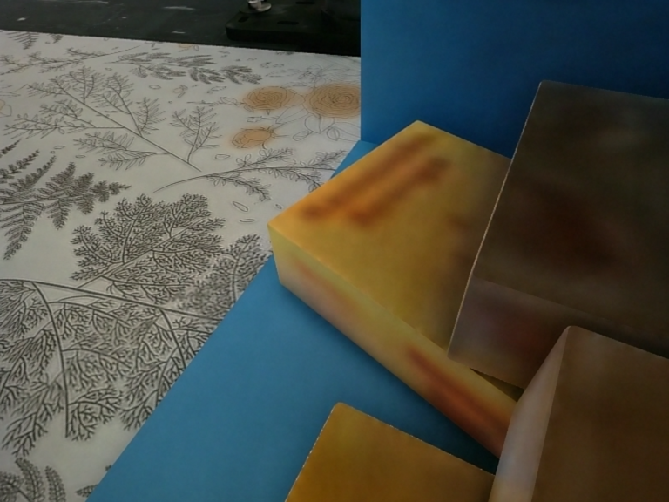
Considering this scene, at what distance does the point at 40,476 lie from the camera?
0.112m

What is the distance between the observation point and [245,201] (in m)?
0.182

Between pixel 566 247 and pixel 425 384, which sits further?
pixel 425 384

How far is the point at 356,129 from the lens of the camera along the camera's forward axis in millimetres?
215

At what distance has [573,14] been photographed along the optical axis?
122 mm

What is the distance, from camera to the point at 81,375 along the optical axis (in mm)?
131

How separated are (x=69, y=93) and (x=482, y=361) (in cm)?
28.1

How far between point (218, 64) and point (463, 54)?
0.601 feet

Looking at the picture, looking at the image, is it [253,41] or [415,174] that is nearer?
[415,174]

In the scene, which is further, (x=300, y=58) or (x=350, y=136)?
(x=300, y=58)

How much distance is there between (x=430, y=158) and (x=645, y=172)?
60mm

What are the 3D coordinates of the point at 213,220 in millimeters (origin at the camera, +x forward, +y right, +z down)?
(175, -49, -12)

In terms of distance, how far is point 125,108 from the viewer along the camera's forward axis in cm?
24.1

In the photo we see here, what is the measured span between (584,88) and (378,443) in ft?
0.305

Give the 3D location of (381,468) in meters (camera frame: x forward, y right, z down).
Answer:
(0.071, 0.008, 0.036)

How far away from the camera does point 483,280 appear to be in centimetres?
6.5

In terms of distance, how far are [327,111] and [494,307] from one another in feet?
0.600

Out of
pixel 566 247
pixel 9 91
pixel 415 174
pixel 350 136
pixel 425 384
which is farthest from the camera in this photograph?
pixel 9 91

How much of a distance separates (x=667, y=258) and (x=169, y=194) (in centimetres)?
17.5

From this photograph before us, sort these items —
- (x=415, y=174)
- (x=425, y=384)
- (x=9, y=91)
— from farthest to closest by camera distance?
(x=9, y=91) → (x=415, y=174) → (x=425, y=384)

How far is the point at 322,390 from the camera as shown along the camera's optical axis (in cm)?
11.0

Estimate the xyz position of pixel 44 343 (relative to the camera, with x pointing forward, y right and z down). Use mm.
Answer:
(139, -94, 30)

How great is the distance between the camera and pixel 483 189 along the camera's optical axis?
120 mm
